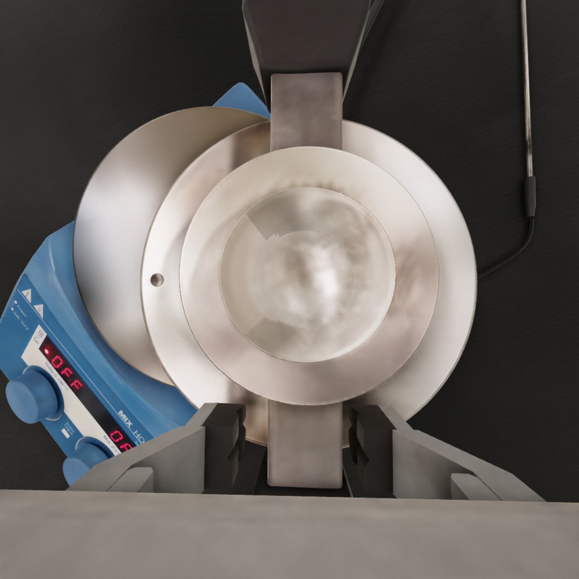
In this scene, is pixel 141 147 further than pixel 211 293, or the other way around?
pixel 141 147

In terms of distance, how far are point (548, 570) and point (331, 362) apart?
1.70 inches

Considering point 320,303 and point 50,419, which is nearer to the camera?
point 320,303

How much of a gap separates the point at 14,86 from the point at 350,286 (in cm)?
35.1

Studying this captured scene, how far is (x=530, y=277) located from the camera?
0.176m

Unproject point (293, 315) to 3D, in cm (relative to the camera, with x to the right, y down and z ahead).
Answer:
(0.1, 1.0, 8.5)

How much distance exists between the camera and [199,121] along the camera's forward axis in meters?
0.104

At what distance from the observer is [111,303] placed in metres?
0.103

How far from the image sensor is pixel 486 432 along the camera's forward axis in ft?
0.572

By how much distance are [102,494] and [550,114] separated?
0.337 metres

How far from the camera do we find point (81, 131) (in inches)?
7.61

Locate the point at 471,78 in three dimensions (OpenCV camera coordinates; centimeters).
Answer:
(15.5, -17.9, 18.2)

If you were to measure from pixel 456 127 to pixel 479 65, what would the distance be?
0.057m

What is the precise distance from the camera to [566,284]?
0.574 feet

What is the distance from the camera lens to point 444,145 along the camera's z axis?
181 millimetres

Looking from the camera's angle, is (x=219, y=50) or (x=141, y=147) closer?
(x=141, y=147)

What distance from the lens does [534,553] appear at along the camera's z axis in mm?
24
